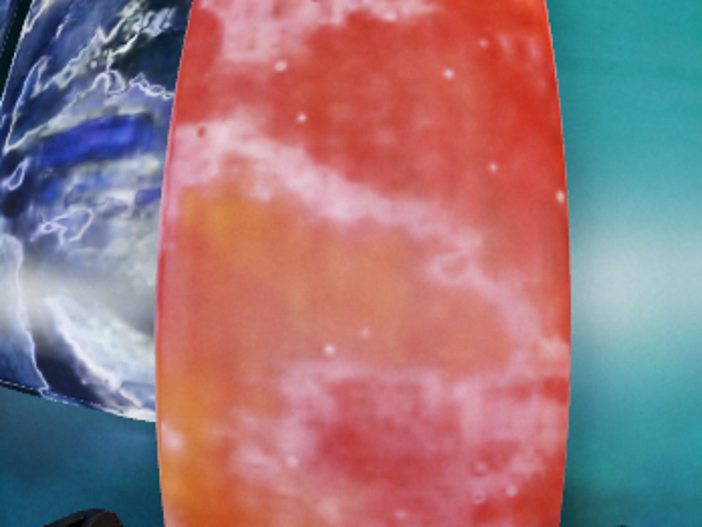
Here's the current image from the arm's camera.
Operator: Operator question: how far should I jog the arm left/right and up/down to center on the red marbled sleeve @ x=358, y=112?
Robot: 1 millimeter right and 68 millimeters up.
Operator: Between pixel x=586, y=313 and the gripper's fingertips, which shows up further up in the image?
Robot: In the image, pixel x=586, y=313 appears further up.
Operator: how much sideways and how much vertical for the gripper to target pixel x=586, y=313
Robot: 54 millimeters right and 21 millimeters up.
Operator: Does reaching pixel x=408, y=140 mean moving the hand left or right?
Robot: Right.
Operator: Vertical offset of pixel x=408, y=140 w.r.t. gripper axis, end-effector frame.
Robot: 62 millimeters up.
